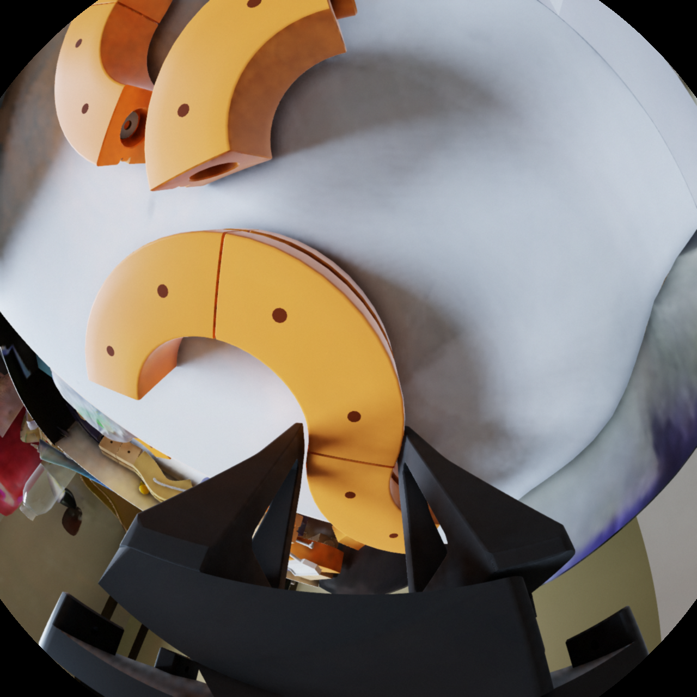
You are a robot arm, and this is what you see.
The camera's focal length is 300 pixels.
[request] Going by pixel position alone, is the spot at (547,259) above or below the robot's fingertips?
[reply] above
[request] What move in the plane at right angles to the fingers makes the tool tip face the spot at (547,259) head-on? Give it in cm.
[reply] right 8.7, up 7.1
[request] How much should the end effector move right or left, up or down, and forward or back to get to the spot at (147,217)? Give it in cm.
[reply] left 9.4, up 9.0, forward 2.8
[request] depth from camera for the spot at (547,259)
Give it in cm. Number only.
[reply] 10.7
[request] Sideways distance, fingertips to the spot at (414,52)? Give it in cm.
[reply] right 2.7
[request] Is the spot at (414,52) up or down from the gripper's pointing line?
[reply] up
